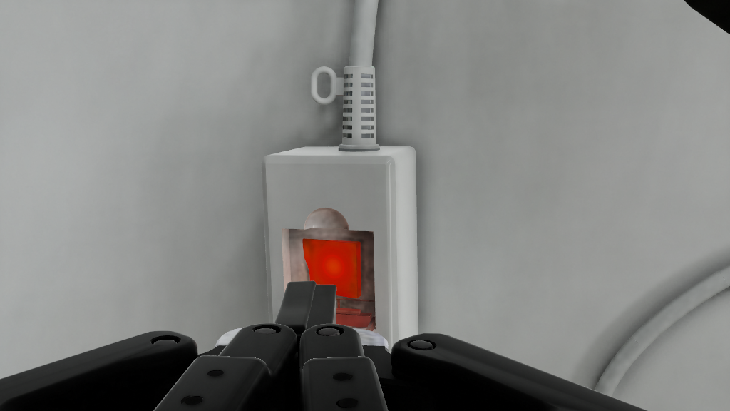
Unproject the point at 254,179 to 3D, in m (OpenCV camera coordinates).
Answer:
(-0.046, -0.011, 0.298)

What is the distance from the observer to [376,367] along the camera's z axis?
139 millimetres

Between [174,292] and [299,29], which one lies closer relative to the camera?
[299,29]

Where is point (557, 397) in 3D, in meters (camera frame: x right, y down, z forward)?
(0.030, 0.030, 0.114)

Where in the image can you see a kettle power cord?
(661, 322)

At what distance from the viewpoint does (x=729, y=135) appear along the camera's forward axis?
248 millimetres

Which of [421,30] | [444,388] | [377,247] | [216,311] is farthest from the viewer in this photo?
[216,311]

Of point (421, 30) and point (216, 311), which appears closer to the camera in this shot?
point (421, 30)

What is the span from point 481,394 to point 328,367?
0.087ft

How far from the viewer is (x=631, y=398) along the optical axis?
10.72 inches

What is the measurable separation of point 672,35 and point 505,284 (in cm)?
10.6

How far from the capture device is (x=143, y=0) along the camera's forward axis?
0.297m

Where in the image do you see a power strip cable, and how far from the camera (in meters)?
[365, 31], 0.256 meters

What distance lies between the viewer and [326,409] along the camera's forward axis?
0.101 m

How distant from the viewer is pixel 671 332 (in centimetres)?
26.5

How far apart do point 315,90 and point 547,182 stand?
3.61 inches

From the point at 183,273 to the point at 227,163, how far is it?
0.175ft

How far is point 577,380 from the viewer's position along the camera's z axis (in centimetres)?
27.7

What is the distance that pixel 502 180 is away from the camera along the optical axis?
10.68 inches
